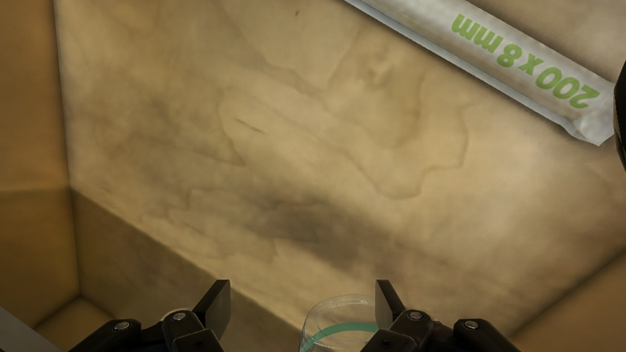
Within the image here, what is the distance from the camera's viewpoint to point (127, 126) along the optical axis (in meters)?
0.210

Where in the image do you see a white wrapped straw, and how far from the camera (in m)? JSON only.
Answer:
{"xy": [517, 70], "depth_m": 0.110}

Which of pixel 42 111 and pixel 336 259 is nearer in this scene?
pixel 336 259

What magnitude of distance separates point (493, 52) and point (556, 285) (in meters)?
0.117

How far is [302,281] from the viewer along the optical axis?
20.9 cm

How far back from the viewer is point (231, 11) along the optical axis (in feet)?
0.498

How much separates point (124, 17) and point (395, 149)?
165mm

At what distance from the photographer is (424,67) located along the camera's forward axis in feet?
0.430

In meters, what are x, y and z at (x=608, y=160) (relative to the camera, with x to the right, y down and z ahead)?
(0.116, -0.006, 0.121)

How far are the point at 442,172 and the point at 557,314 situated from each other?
0.291ft

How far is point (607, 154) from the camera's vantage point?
0.120 metres

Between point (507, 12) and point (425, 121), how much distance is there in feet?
0.158

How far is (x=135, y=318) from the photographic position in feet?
1.052

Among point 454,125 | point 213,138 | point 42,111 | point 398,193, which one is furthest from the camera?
point 42,111

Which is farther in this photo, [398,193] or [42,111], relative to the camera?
[42,111]

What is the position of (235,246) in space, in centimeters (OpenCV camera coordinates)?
(-5.5, 5.0, 22.0)

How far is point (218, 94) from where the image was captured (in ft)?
0.569

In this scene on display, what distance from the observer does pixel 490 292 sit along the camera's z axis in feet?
0.530
